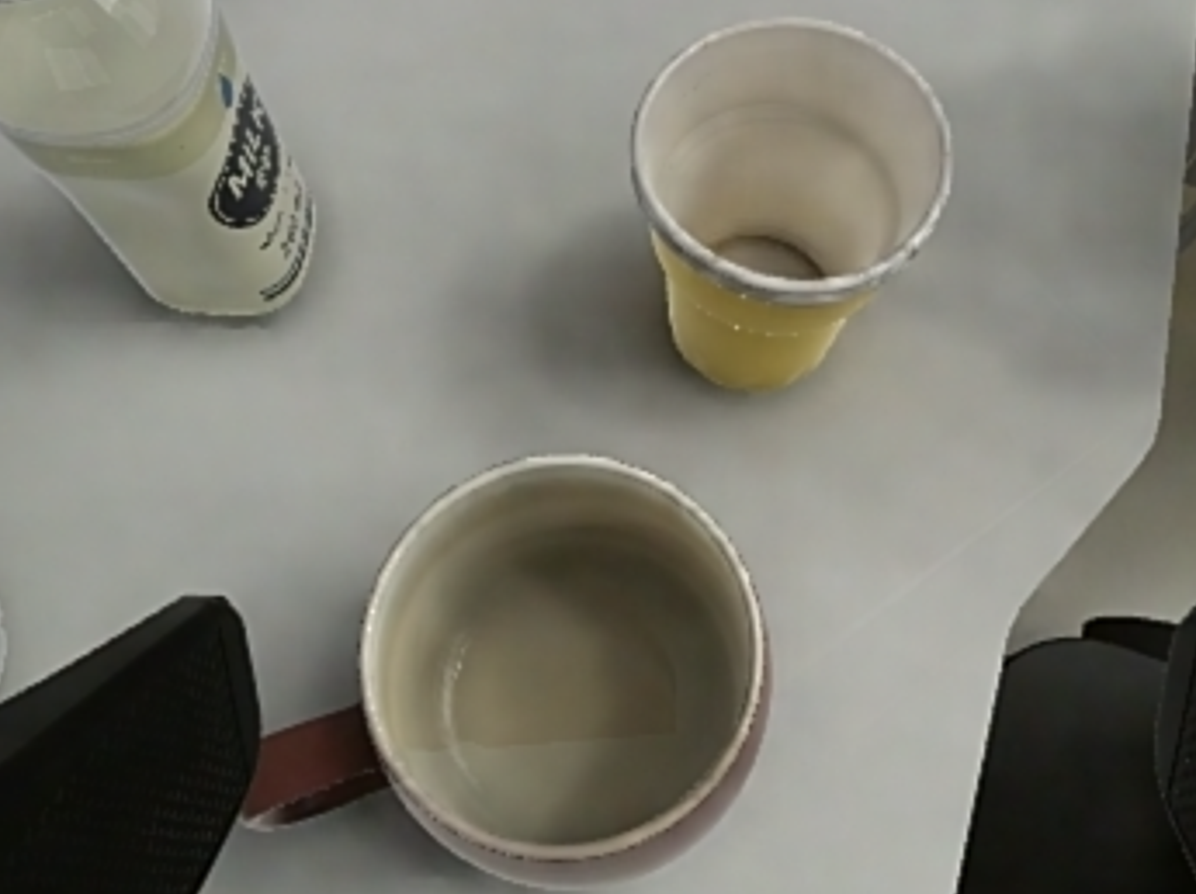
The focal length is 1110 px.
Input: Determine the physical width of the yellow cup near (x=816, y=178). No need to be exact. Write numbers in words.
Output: Seven centimetres.
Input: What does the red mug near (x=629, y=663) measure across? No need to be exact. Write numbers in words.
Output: Eight centimetres.
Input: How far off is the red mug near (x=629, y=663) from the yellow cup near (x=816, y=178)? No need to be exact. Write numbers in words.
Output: Fourteen centimetres.
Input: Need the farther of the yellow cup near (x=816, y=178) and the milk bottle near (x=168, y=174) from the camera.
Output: The yellow cup.
